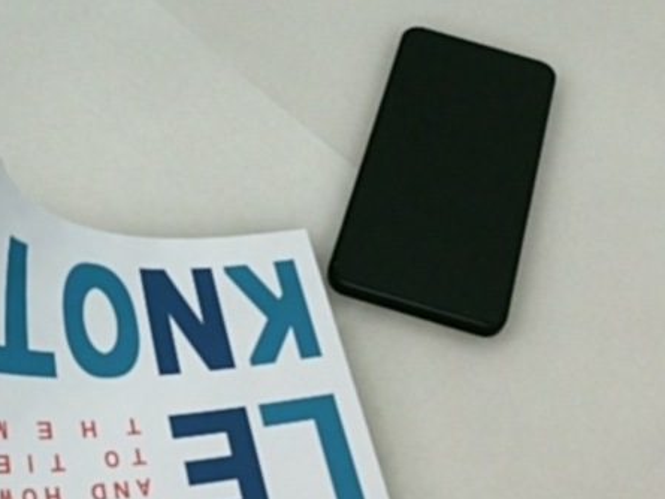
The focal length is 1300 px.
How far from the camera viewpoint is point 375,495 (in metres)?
0.440

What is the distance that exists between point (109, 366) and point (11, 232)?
0.057 meters

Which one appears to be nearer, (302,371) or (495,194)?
(302,371)

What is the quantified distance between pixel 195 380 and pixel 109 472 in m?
0.047

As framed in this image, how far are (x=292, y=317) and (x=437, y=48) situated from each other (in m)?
0.166

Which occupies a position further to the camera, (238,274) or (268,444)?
(238,274)

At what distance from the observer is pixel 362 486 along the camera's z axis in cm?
44.1

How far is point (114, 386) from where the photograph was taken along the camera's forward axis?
1.446ft

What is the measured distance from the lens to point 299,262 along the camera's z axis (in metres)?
0.491

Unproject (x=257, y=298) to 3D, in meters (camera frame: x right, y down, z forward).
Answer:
(-0.028, 0.018, 0.478)

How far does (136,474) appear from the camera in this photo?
16.77 inches

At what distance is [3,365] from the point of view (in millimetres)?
423

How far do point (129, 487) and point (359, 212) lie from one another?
153 millimetres

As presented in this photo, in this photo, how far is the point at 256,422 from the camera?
0.448 meters

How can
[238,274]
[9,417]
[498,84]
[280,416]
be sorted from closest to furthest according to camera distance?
[9,417], [280,416], [238,274], [498,84]

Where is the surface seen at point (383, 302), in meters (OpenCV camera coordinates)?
(0.019, 0.020, 0.498)

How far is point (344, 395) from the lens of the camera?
18.12 inches
